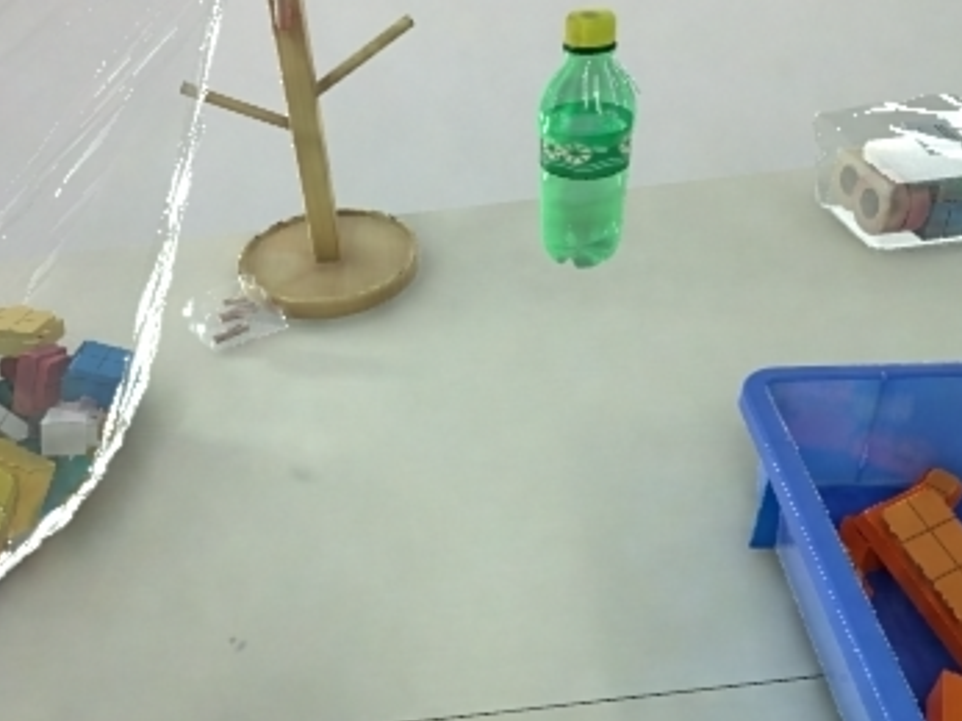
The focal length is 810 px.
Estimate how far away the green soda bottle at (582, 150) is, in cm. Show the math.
Physical size ≈ 13.6 cm
Edge pixels: (569, 257), (595, 47)
Size in pixels = √((595 − 569)² + (257 − 47)²) = 212 px
Depth = focal length × physical size ÷ size in pixels = 810 × 13.6 ÷ 212 = 52.0 cm
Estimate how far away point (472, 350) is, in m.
0.498
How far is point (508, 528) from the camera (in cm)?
38.4
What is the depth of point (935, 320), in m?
0.479
